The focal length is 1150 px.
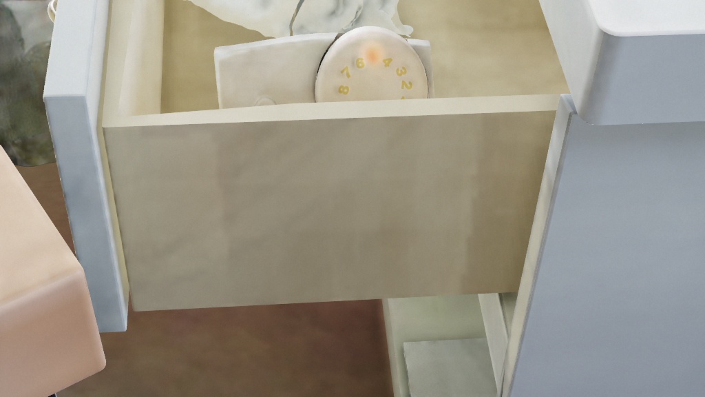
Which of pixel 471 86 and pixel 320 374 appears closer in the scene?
pixel 471 86

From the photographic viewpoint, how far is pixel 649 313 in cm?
52.1

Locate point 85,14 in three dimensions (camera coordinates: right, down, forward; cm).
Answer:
(-10.7, -7.4, 46.3)

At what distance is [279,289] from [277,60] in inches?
4.29

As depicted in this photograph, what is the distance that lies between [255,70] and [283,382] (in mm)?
601

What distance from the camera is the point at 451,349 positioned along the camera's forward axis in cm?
102.5

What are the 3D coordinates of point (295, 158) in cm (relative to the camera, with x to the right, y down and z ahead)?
(-2.3, -1.6, 47.4)

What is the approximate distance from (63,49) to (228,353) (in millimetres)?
708

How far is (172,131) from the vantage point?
45.7cm

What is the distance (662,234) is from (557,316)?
0.064 metres

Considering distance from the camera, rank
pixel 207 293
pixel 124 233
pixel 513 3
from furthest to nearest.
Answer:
pixel 513 3 > pixel 207 293 > pixel 124 233

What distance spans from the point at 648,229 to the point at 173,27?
1.051 feet

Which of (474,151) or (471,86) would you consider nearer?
(474,151)

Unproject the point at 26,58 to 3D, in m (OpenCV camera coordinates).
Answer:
(-0.275, -0.118, 0.972)

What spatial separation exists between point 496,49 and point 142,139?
0.275 metres

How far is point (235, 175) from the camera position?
0.478m

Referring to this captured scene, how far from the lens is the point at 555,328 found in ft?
1.715

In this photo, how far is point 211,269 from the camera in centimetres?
51.9

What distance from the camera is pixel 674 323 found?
52.8 centimetres

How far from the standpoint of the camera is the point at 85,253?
493 millimetres

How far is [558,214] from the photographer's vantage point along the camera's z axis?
18.36 inches

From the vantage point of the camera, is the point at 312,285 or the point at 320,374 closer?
the point at 312,285

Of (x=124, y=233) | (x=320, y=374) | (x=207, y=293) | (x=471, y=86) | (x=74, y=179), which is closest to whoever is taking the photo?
(x=74, y=179)
